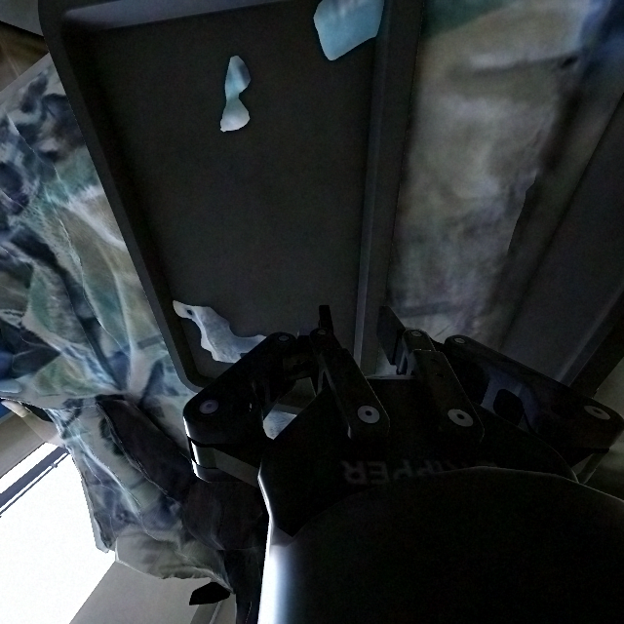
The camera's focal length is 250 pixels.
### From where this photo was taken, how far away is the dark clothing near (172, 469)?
0.492 m

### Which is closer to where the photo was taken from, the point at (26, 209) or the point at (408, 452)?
the point at (408, 452)

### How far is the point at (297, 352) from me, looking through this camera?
0.118 m

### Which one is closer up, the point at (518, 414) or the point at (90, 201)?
the point at (518, 414)

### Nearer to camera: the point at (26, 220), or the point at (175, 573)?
the point at (26, 220)

